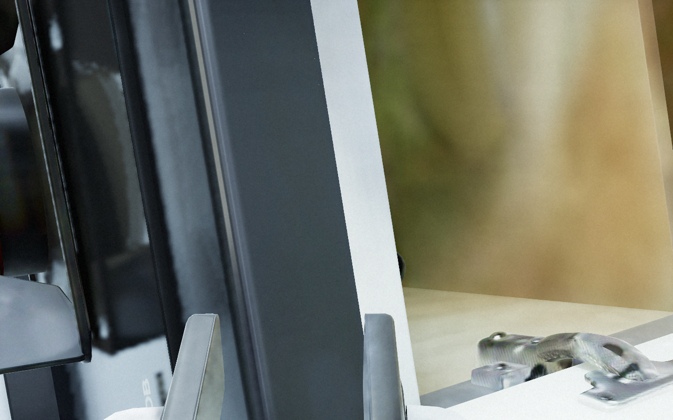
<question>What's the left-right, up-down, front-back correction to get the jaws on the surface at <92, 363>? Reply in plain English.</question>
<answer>I can touch the surface at <92, 363> with my fingertips by moving 12.8 cm left, 18.2 cm down and 21.1 cm forward.</answer>
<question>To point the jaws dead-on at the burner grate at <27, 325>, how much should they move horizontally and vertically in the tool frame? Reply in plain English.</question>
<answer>To center the burner grate at <27, 325> on the tool axis, the gripper moves 15.2 cm left and 14.3 cm down.</answer>
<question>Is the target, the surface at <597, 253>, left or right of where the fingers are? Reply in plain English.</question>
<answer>The side of the gripper that the surface at <597, 253> is on is the right.</answer>
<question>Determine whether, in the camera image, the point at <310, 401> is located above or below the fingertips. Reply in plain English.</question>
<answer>The point at <310, 401> appears below the fingertips in the camera image.</answer>
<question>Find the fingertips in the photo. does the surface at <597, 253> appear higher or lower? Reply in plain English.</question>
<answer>In the photo, the surface at <597, 253> appears higher than the fingertips.</answer>
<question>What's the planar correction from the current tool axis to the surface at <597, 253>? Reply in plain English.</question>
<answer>In gripper coordinates, pointing the fingers straight at the surface at <597, 253> calls for a shift of 16.7 cm right and 14.7 cm down.</answer>
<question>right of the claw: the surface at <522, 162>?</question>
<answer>Yes</answer>
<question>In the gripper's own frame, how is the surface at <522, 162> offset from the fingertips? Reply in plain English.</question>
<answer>The TCP reaches the surface at <522, 162> after a tool-frame translation of 13.3 cm right, 11.8 cm down and 33.8 cm forward.</answer>
